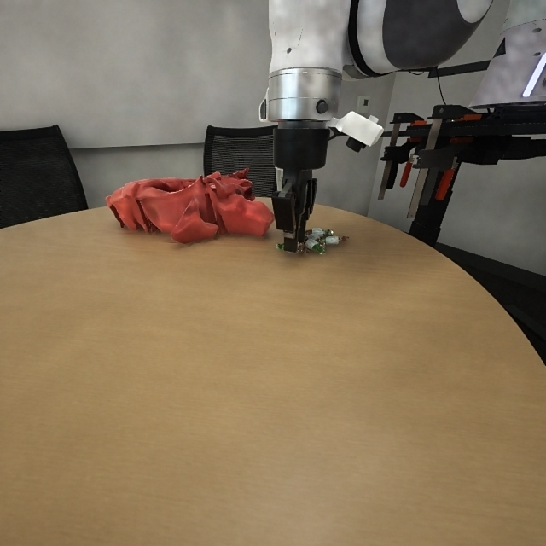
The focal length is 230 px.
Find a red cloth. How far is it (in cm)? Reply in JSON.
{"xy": [150, 206], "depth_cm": 42.2}
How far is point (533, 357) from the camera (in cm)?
20.8
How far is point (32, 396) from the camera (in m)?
0.179
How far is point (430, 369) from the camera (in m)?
0.197
